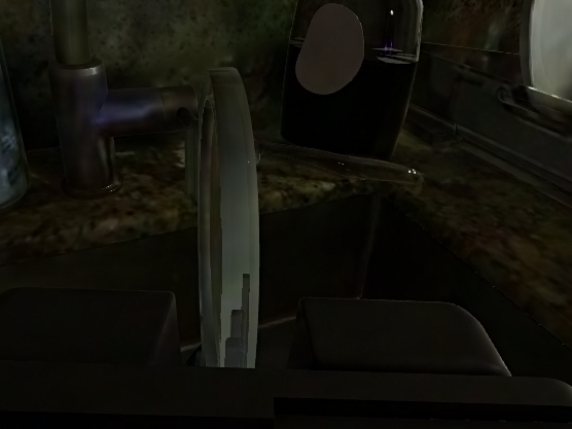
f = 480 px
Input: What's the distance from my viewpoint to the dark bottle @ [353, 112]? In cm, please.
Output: The depth is 44.9 centimeters.
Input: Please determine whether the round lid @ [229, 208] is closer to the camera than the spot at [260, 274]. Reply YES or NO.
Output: YES
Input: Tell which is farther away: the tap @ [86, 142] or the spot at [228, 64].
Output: The spot at [228, 64] is the more distant one.
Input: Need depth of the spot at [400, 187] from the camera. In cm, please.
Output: 44.8 centimeters, roughly.
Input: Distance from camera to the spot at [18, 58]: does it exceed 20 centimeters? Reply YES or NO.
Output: YES
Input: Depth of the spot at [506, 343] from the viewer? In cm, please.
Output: I'd say 36.7 centimeters.
